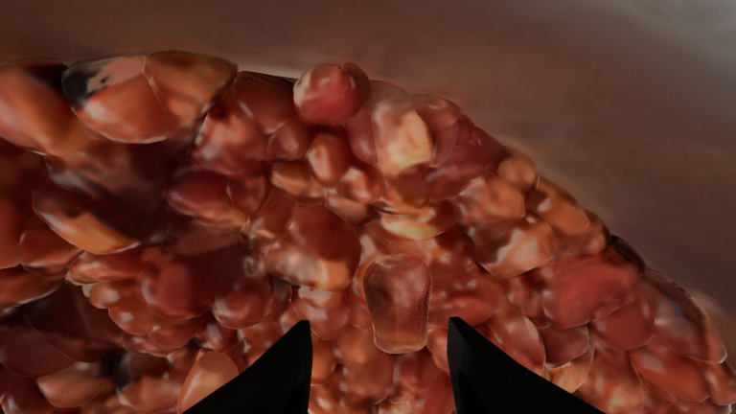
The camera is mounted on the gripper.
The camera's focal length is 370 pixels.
how wide the dark pink meat chunk @ x=407, y=315 is? Tell me briefly. Answer: Approximately 20 mm.
Could you tell me how long the dark pink meat chunk @ x=407, y=315 is in the real world? Tell me briefly. Answer: Approximately 35 mm.
In this picture, how far from the camera is the dark pink meat chunk @ x=407, y=315? Answer in a sentence. Answer: The dark pink meat chunk @ x=407, y=315 sits about 119 mm away.
